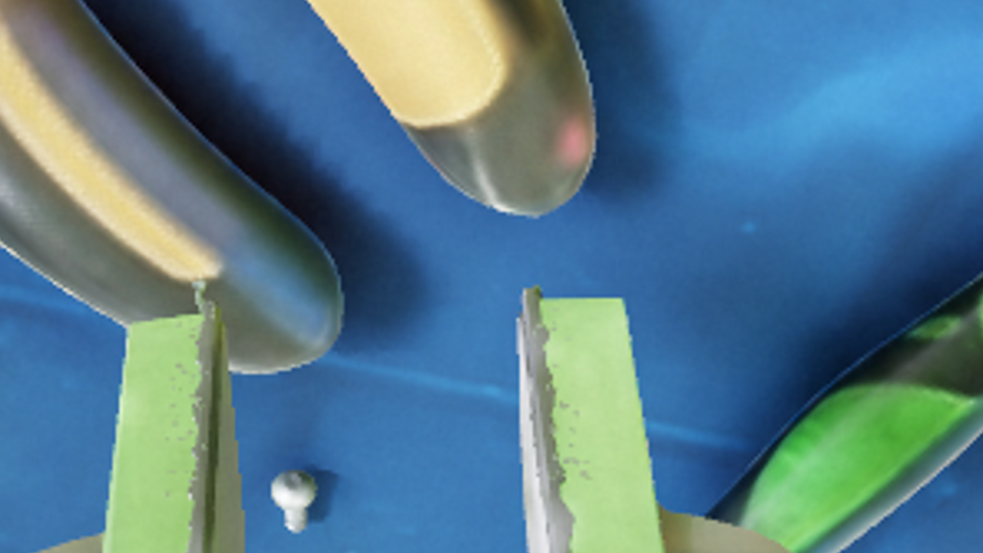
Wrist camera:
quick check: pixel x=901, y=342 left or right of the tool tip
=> right
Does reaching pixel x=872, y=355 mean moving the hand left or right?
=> right
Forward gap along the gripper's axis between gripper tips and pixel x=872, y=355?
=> 5.2 centimetres
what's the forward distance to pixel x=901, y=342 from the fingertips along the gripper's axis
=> 5.1 centimetres
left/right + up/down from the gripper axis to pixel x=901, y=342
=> right 6.4 centimetres, then down 3.2 centimetres
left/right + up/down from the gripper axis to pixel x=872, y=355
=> right 6.1 centimetres, then down 3.5 centimetres
